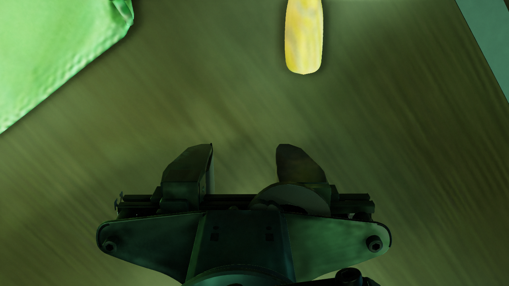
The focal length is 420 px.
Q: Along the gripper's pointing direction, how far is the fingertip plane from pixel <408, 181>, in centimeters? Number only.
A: 4.7
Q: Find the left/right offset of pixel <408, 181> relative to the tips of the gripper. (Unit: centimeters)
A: 9.8 right
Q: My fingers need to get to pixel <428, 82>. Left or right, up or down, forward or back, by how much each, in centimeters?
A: 10.3 right, then 3.3 up, then 5.0 forward
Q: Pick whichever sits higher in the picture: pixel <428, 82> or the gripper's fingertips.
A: Pixel <428, 82>.
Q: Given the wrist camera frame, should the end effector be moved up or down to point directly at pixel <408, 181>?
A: down
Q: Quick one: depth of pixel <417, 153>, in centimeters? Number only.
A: 25.5
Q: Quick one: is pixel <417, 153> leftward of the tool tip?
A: Nope.
